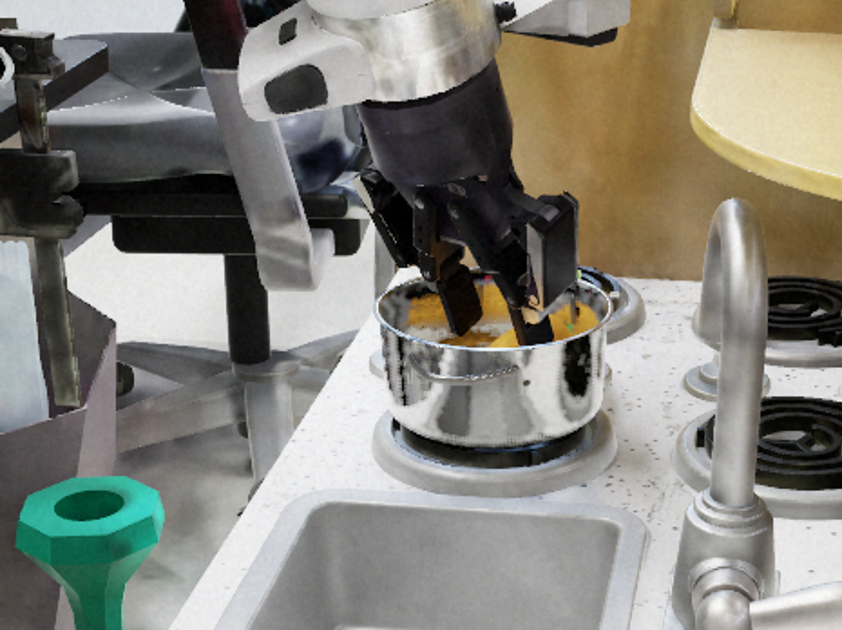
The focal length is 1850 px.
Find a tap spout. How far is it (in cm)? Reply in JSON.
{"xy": [745, 265], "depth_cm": 76.8}
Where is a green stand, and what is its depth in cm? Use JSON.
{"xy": [124, 515], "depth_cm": 170.4}
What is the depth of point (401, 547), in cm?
95.3
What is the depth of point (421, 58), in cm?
87.2
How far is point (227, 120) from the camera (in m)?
1.822
